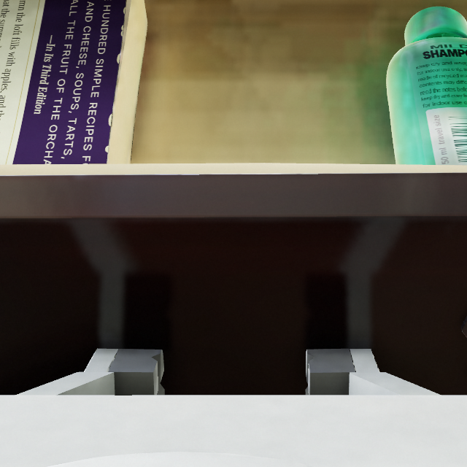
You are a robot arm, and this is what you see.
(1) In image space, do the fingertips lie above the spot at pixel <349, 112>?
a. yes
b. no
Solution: b. no
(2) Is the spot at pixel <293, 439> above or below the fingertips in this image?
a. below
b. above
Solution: a. below
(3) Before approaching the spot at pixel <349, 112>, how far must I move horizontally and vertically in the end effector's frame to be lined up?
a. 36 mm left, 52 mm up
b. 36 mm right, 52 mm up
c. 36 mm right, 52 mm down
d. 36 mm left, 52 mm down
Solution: b. 36 mm right, 52 mm up
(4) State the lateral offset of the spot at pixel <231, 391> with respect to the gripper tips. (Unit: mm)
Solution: 1 mm left
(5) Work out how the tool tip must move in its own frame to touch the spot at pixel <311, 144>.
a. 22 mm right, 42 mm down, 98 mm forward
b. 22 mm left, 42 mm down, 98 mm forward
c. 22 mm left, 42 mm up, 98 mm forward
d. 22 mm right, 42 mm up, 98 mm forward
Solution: d. 22 mm right, 42 mm up, 98 mm forward
